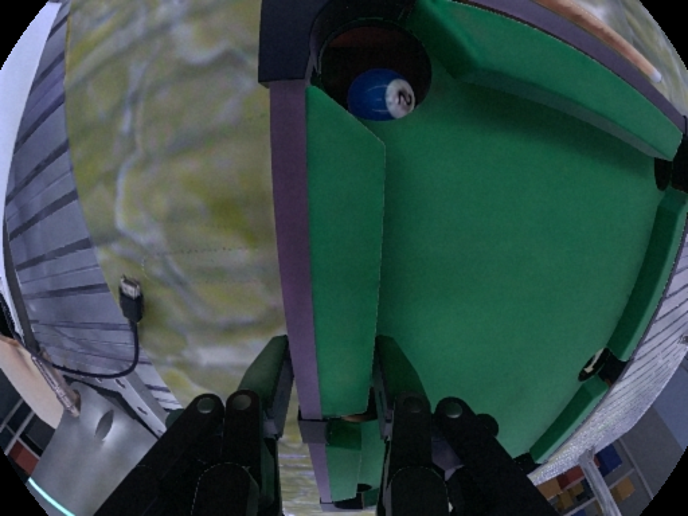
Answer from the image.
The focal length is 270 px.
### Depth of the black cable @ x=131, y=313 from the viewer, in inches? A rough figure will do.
About 6 in

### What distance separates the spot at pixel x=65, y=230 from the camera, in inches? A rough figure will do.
About 5 in

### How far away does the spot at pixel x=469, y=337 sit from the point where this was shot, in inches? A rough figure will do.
About 4 in

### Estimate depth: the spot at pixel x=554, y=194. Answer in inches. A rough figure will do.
About 3 in

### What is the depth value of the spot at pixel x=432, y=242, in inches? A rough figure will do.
About 3 in

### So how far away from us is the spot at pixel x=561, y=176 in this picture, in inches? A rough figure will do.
About 3 in

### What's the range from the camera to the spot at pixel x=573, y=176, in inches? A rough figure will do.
About 3 in

